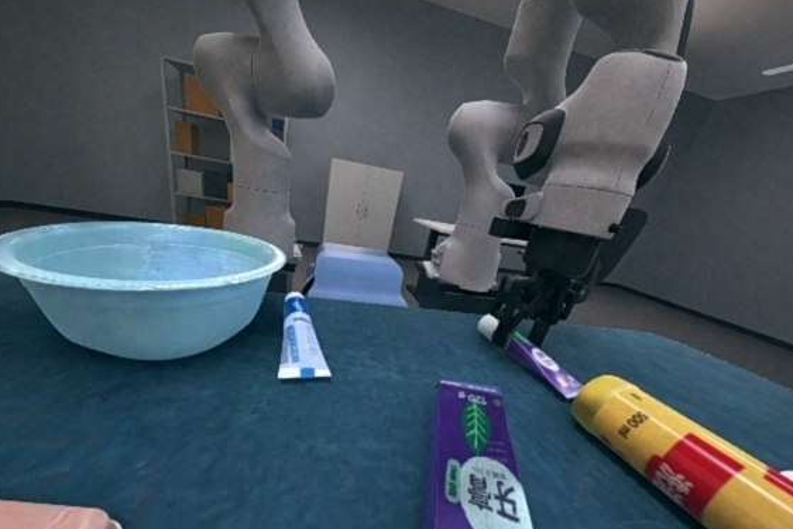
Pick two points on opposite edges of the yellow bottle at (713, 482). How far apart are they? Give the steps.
Actual size ≈ 5.9 cm
Edge pixels: (688, 512), (740, 450)
Size in the image = √((740 − 688)² + (512 − 450)²) = 81 px
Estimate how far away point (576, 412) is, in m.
0.290
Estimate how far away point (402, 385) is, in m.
0.312
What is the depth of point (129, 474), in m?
0.180
